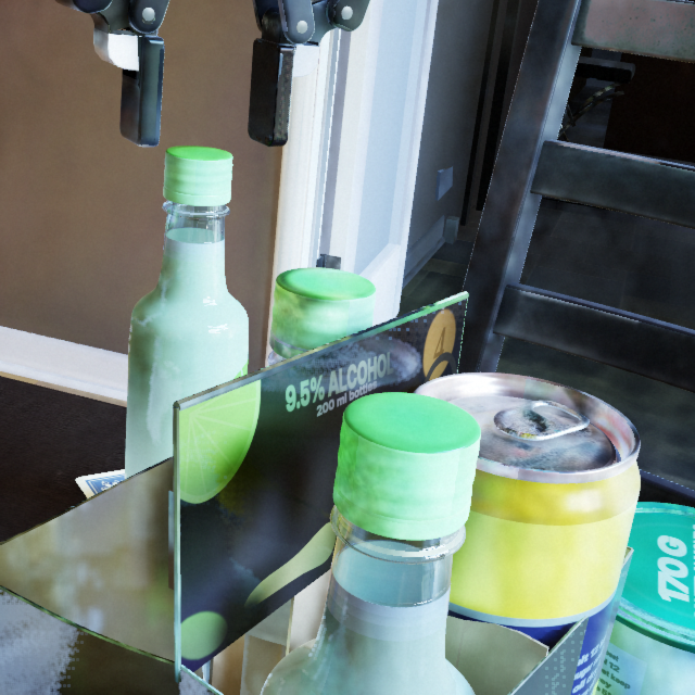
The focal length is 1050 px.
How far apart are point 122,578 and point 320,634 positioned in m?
0.090

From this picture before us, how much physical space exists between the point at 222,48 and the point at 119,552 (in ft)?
6.025

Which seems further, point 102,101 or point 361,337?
point 102,101

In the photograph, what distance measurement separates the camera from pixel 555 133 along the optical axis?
91.6 centimetres

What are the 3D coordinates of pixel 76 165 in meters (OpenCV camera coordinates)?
(-0.556, -0.373, 2.160)

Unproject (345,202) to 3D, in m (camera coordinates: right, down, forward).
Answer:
(-0.003, -0.298, 2.168)

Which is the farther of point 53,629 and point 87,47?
point 87,47

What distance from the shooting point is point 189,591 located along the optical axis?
0.201 m

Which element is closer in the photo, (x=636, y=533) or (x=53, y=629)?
(x=53, y=629)

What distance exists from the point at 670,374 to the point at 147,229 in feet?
4.878

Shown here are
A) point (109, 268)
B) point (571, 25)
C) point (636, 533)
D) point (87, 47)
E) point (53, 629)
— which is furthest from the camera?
point (109, 268)

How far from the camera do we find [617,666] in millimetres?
327

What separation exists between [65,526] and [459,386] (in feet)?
0.335

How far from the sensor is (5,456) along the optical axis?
0.499 m

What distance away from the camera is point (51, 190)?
219.6 cm

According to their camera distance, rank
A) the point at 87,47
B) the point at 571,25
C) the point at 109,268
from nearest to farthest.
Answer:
the point at 571,25
the point at 87,47
the point at 109,268

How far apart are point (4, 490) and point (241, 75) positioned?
1.636 m

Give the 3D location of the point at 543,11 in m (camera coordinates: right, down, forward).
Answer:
(0.166, -0.285, 0.892)

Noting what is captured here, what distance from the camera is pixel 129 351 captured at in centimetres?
41.8

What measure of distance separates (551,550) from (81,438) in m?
0.349

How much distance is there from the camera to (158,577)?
29.2 cm

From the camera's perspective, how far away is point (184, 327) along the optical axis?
40.2cm

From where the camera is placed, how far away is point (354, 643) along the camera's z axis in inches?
7.77
